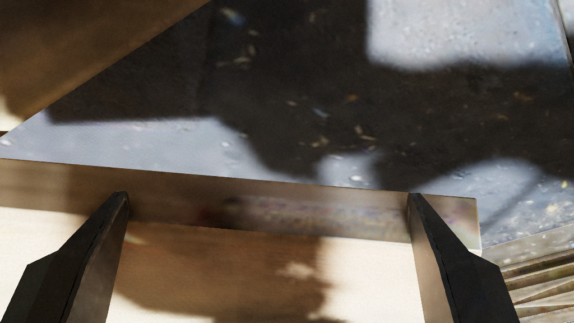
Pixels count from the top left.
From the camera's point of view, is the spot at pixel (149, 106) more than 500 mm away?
Nope.
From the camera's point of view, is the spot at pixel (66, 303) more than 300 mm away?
Nope.
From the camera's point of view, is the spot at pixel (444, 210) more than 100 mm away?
Yep.
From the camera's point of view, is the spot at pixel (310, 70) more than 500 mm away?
Nope.
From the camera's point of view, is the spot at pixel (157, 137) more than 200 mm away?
Yep.
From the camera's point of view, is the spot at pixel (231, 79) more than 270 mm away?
Yep.
